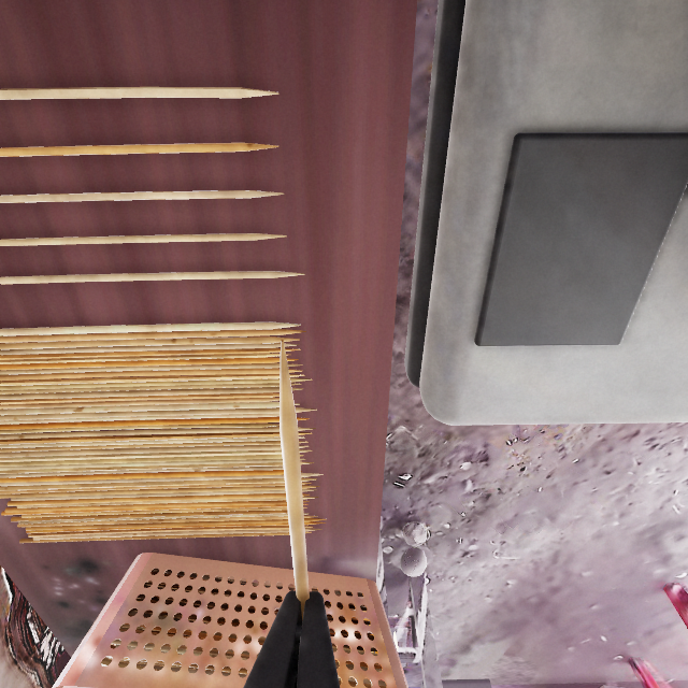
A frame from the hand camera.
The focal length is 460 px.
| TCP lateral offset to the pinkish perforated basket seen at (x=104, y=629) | 16 centimeters left |
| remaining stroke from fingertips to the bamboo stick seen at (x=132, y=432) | 18 centimeters |
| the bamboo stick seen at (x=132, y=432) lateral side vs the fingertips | left |
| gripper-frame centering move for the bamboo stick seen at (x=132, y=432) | 13 centimeters left, 8 centimeters down |
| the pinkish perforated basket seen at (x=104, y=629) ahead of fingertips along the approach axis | 13 centimeters |
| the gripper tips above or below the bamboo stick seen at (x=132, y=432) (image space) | below |
